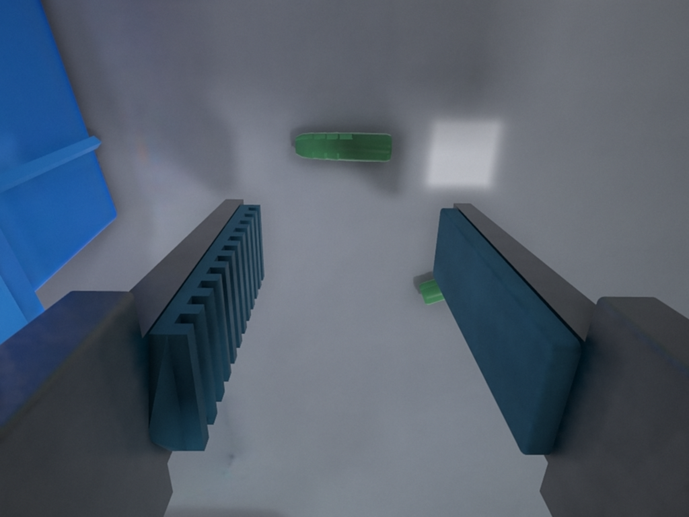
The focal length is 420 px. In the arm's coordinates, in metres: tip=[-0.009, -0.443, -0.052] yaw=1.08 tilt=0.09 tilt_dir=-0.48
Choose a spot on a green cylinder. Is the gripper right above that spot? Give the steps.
Green cylinder: at (330, 146)
Where the gripper would land: (344, 192)
Offset right in the image ≈ -0.004 m
Offset up in the image ≈ 0.015 m
Image right, in the arm's axes = (cos(yaw), sin(yaw)) = (cos(1.08), sin(1.08)) = (0.471, 0.882)
Image up, in the arm's axes = (-sin(yaw), cos(yaw)) = (-0.882, 0.471)
Move = offset right × image right + offset up × image up = -0.004 × (0.471, 0.882) + 0.015 × (-0.882, 0.471) = (-0.015, 0.004) m
New position = tip + move = (-0.009, -0.443) + (-0.015, 0.004) = (-0.024, -0.439) m
Length of the move = √((-0.015)² + 0.004²) = 0.016 m
Lined up (within 0.02 m)? 0.016 < 0.02, so yes
